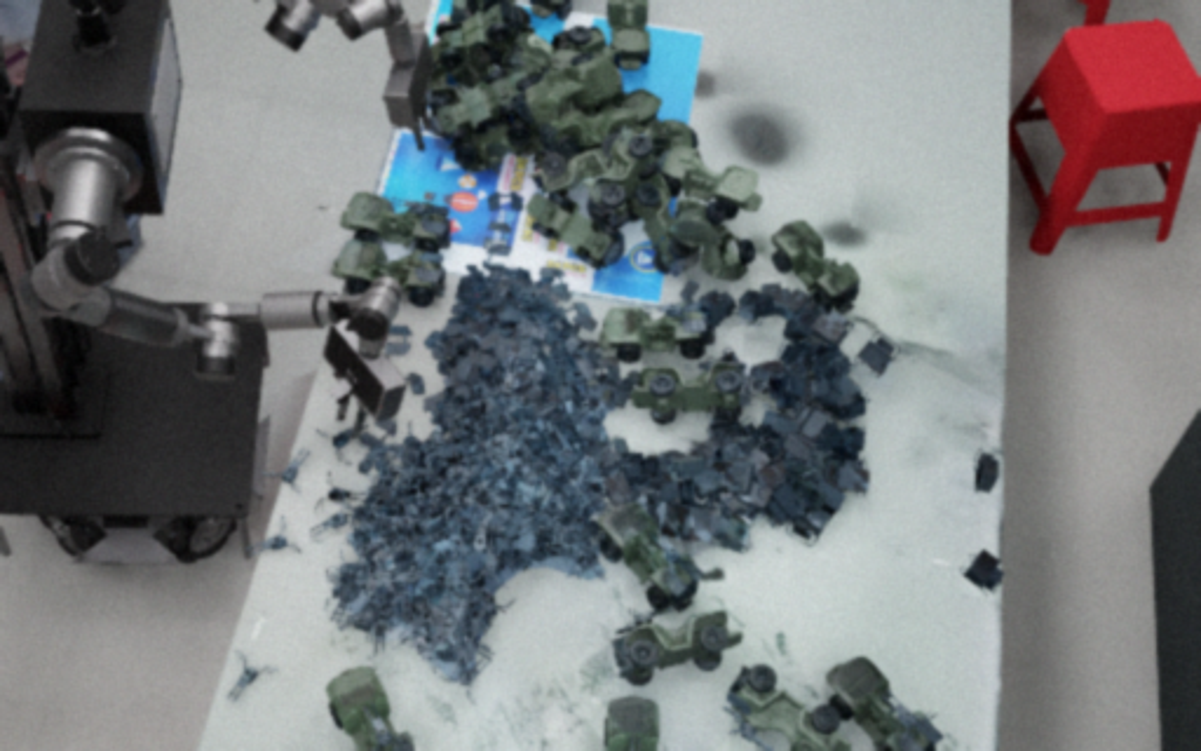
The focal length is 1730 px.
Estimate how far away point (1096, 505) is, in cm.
379.9
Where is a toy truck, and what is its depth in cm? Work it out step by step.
Position in the image: (667, 580)
Opposite edges: (608, 511), (693, 596)
Size in pixels = √((693 − 608)² + (596 − 511)²) = 120 px
Physical size ≈ 19.3 cm
Depth = focal length × physical size ÷ size in pixels = 1730 × 19.3 ÷ 120 = 278.2 cm
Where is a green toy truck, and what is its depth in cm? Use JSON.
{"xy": [463, 120], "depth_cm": 320.5}
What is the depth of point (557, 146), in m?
3.121
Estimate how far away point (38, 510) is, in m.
3.214
